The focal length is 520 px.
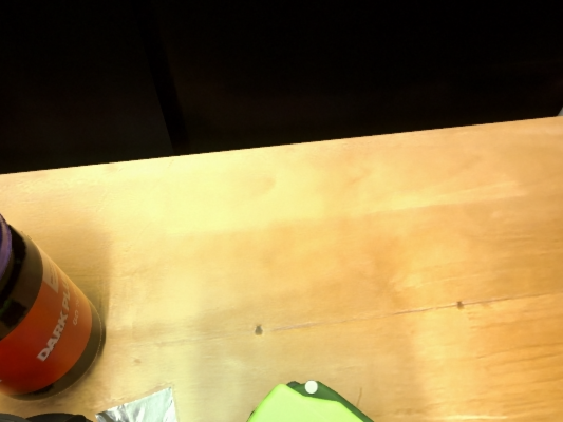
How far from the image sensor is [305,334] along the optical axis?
1.091 feet

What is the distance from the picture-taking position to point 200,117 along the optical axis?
2.653ft

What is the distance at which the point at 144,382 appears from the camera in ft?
1.050

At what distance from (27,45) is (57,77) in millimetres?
51

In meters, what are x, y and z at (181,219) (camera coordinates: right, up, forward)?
(-0.074, -0.007, 0.380)

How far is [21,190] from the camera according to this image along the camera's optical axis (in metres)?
0.397

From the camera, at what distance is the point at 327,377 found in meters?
0.318

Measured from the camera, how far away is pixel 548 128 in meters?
0.416

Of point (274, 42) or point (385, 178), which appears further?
point (274, 42)

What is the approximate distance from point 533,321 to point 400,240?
0.101 meters

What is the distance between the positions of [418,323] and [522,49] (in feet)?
1.714

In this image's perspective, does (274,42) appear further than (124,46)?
Yes

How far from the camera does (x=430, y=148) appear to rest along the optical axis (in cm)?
40.8

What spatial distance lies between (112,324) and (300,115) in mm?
512

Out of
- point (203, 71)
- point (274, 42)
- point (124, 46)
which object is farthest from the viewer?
point (203, 71)

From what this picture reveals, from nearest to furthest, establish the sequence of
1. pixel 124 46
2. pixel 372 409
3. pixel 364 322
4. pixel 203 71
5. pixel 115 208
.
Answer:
pixel 372 409, pixel 364 322, pixel 115 208, pixel 124 46, pixel 203 71

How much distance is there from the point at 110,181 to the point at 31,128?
39.5cm

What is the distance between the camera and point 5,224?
0.237 metres

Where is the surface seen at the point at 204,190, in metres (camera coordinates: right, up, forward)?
(-0.058, 0.016, 0.393)

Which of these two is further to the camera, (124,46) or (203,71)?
(203,71)

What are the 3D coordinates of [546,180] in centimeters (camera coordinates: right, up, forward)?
(20.3, 2.3, 38.9)

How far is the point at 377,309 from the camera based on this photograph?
1.115 feet

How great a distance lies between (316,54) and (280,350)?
0.462 meters
